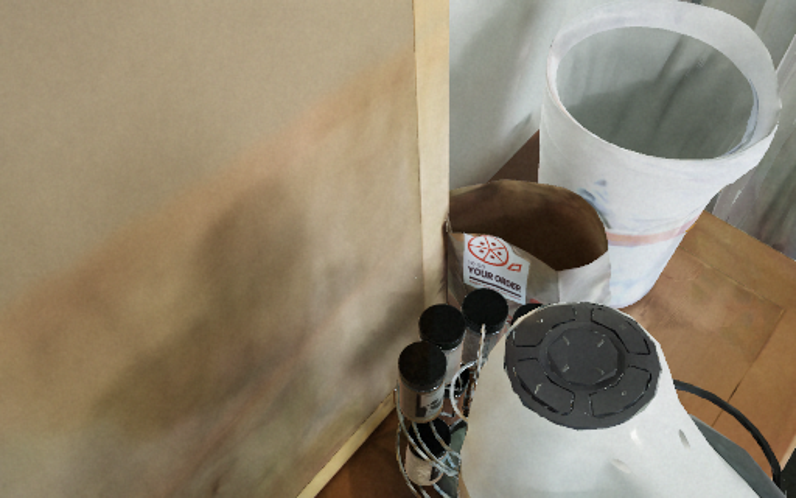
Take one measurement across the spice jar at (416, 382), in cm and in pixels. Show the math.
Real size ~ 4.1 cm
Edges: (399, 382), (444, 382)
Size in the image = 444 - 399 = 45 px
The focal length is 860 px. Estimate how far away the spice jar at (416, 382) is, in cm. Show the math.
Depth = focal length * real size / size in the image = 860 * 4.1 / 45 = 78.4 cm
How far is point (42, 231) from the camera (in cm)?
44.1
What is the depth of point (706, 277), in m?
1.12
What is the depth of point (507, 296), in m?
0.88
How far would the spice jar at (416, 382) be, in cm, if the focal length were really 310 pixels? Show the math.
Depth = focal length * real size / size in the image = 310 * 4.1 / 45 = 28.2 cm
